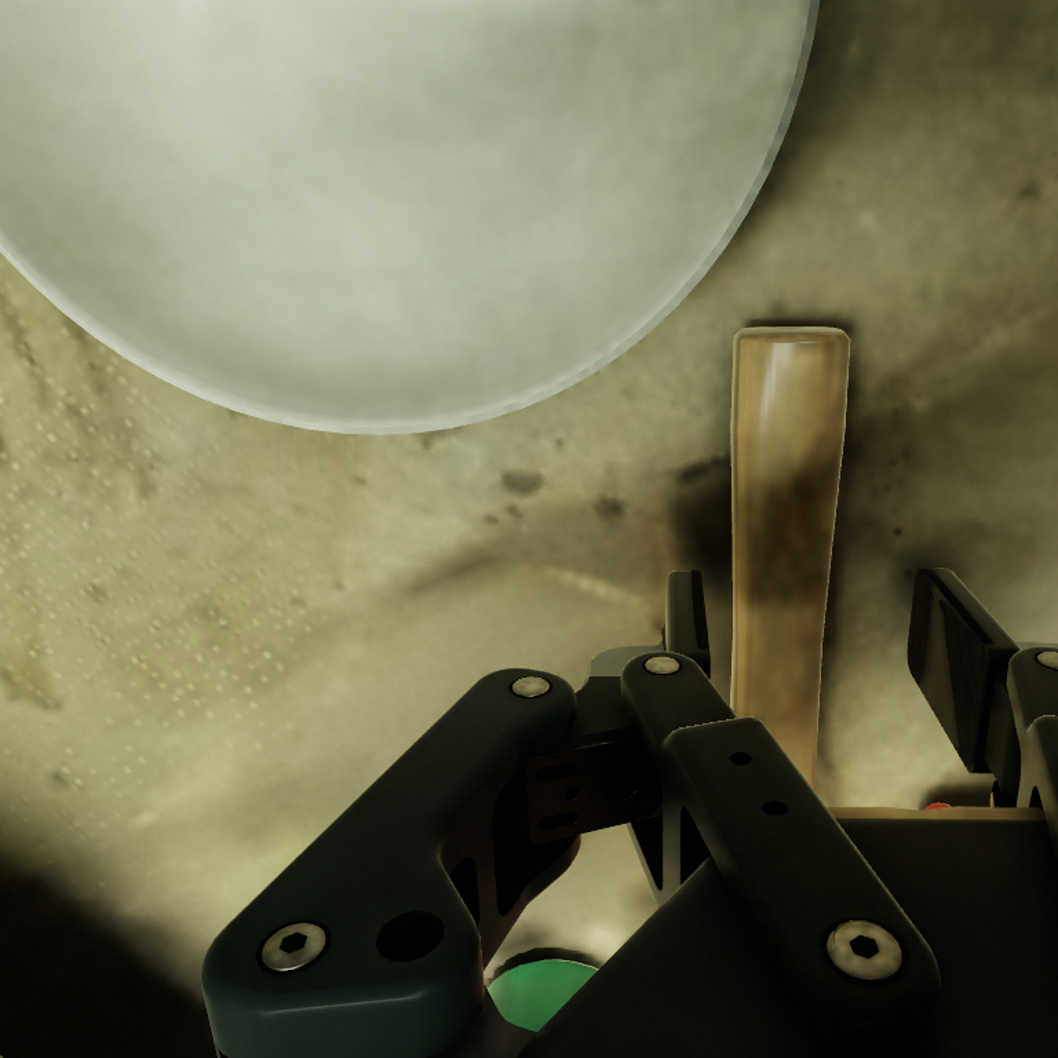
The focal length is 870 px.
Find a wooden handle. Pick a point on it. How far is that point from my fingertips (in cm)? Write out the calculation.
Where the fingertips would meet: at (803, 611), depth ~ 17.1 cm
Wooden handle: at (783, 397), depth ~ 17.7 cm
Ahead = object depth - fingertip depth = 17.7 - 17.1 = 0.6 cm
Right of the fingertips ~ -0.3 cm
Down from the fingertips ~ -4.3 cm
Distance = sqrt(ahead**2 + right**2 + down**2) = sqrt(0.6**2 + (-0.3)**2 + (-4.3)**2) = 4.4 cm
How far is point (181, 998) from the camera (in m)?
0.26
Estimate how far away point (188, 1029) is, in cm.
26.1
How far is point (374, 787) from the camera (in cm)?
9.8
